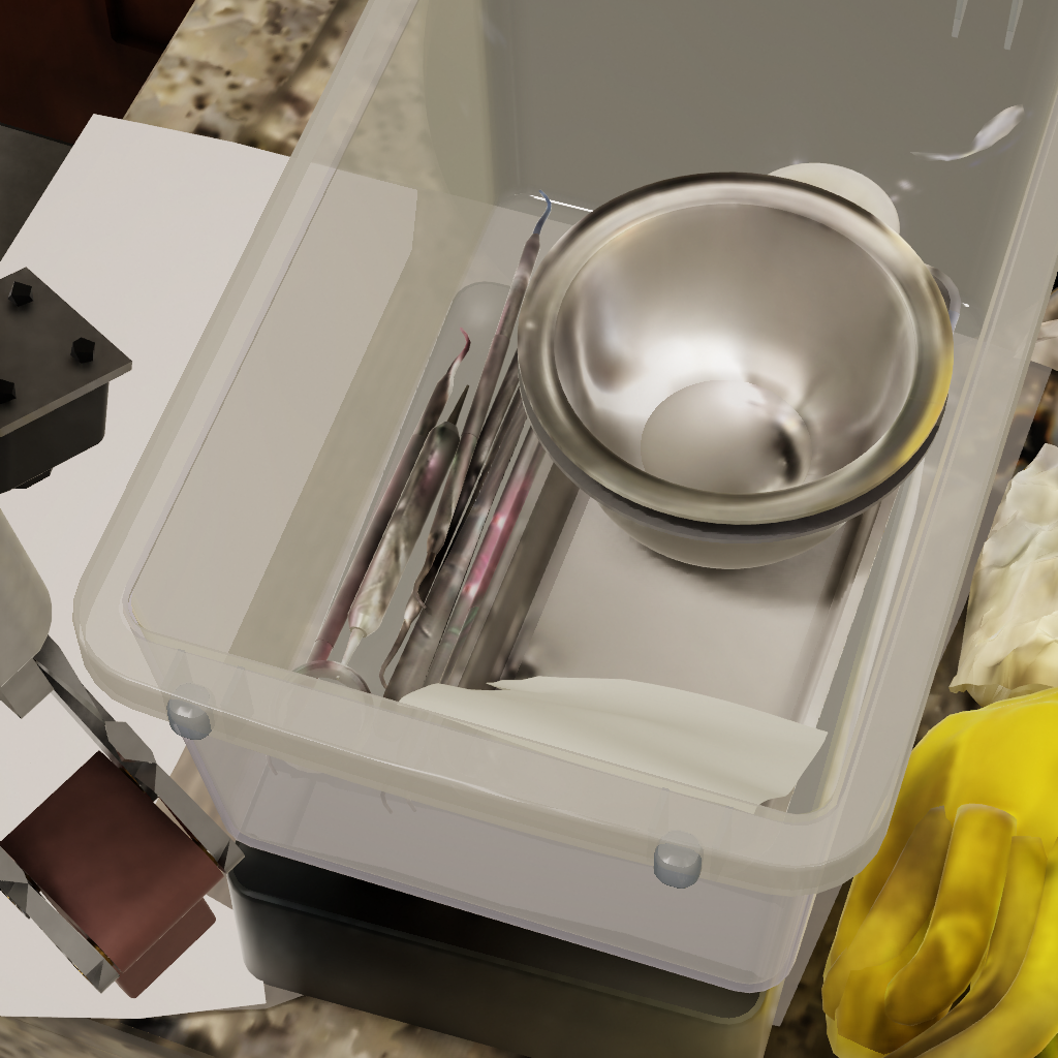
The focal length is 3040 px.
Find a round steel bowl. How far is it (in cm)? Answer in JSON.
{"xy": [720, 360], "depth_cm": 82.8}
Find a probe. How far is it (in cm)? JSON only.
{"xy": [489, 376], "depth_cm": 83.7}
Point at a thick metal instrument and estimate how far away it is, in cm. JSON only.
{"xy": [405, 537], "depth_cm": 80.5}
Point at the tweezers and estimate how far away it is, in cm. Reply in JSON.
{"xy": [431, 617], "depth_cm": 79.7}
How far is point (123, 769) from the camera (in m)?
0.492
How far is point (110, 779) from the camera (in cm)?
48.9
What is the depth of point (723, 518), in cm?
74.4
